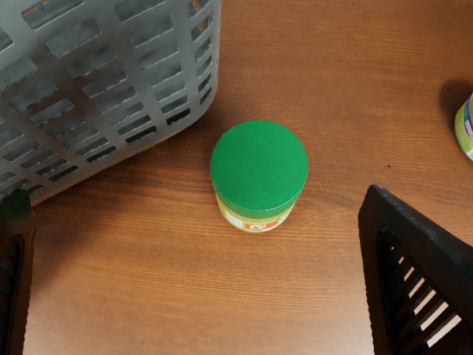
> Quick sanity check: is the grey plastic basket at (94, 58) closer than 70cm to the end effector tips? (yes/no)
Yes.
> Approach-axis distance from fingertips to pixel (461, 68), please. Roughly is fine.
Pixel (461, 68) is 0.24m ahead.
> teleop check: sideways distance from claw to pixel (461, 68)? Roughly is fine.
My estimate is 0.31m right.
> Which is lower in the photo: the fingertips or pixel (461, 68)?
In the photo, the fingertips appear lower than pixel (461, 68).
